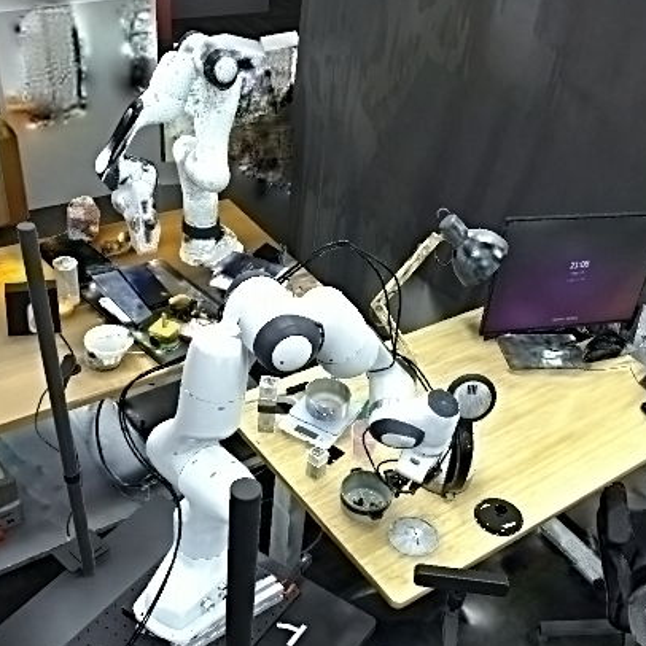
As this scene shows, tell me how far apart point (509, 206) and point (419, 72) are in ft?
2.059

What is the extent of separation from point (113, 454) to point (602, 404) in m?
1.717

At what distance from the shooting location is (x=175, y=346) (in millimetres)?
2500

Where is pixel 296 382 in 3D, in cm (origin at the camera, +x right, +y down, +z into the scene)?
(-7.0, 16.6, 231.4)

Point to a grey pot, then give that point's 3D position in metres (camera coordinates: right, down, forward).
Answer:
[371, 487], at (0.118, 0.397, 1.995)

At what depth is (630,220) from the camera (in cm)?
228.7

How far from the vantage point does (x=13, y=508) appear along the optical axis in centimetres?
271.2

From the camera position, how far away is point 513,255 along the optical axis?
7.350 feet

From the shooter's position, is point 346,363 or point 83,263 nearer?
point 346,363

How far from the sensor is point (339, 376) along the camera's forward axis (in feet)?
4.965

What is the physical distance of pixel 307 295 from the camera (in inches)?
57.33

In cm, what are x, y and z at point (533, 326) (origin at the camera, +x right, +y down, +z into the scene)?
(61.1, 1.2, 240.4)

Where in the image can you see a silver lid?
(414,529)

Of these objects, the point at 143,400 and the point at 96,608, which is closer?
the point at 96,608

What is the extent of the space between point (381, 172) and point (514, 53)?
0.865 meters

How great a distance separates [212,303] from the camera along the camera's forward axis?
2.709m

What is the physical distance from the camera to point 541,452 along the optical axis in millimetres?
2172

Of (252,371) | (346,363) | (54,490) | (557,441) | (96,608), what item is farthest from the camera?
(252,371)

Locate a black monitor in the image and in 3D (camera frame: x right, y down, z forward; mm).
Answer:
(586, 250), at (727, -198, 2302)

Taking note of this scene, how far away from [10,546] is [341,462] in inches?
49.20
